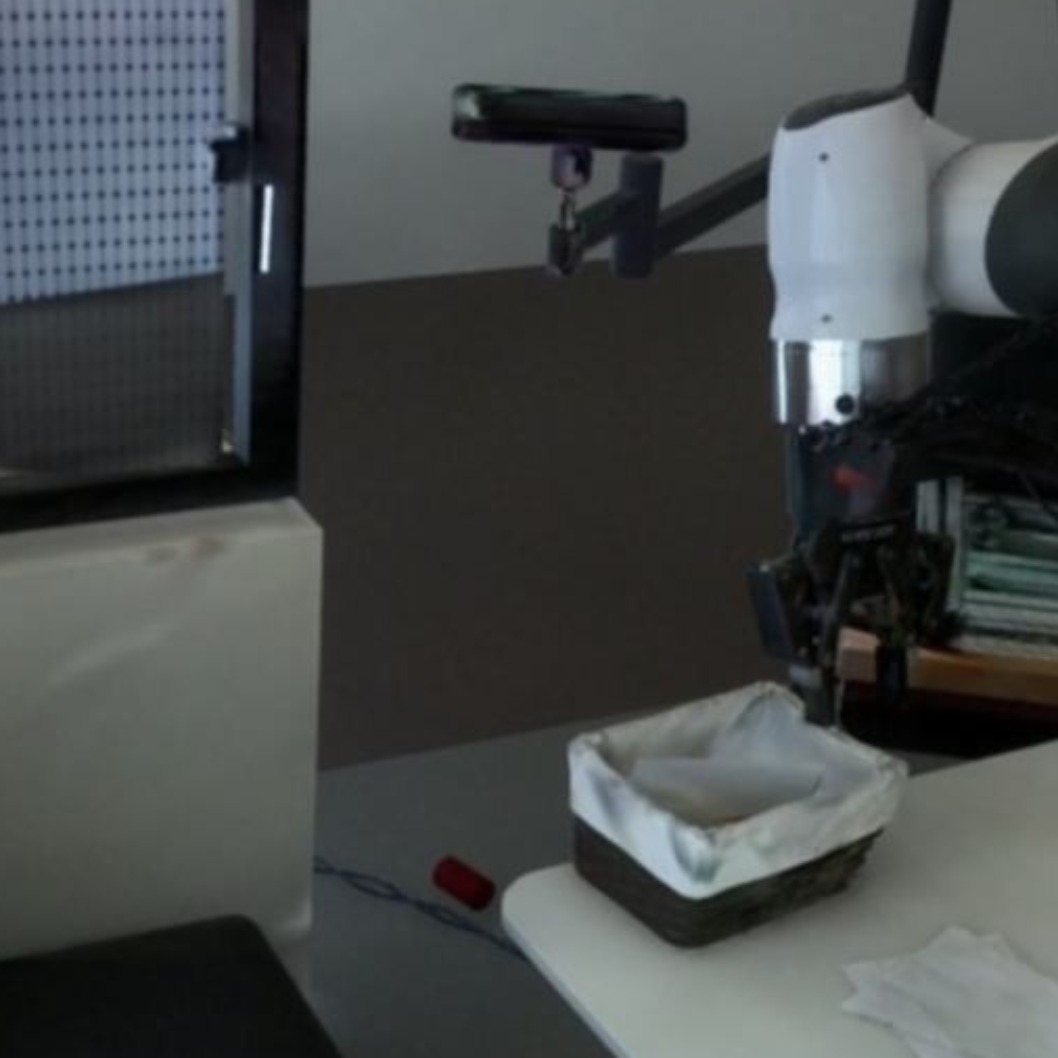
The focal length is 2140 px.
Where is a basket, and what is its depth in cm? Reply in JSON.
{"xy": [655, 858], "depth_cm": 130.8}
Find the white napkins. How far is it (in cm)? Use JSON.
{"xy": [975, 1008], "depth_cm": 128.8}
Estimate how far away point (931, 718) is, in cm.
176.6
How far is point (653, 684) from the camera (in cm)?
311.5
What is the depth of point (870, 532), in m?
1.24
